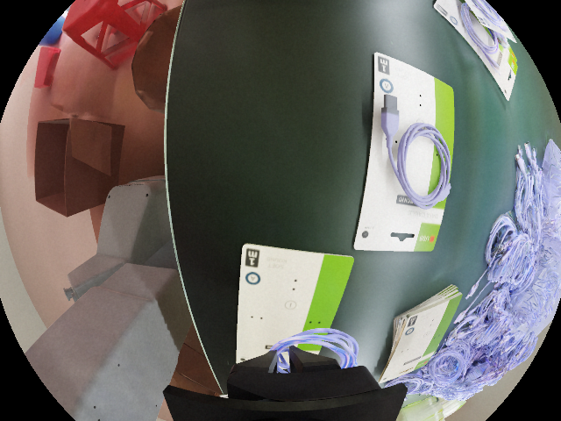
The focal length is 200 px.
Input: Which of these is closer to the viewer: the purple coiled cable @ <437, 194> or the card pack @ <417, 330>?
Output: Should be the purple coiled cable.
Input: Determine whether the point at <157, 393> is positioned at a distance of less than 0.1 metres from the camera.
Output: no
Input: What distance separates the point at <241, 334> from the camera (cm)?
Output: It's 19.3 centimetres away.
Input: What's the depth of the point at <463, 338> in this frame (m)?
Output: Roughly 0.226 metres.
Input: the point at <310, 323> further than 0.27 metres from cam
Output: no
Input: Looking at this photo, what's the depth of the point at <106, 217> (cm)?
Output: Somewhere near 49.6 centimetres.
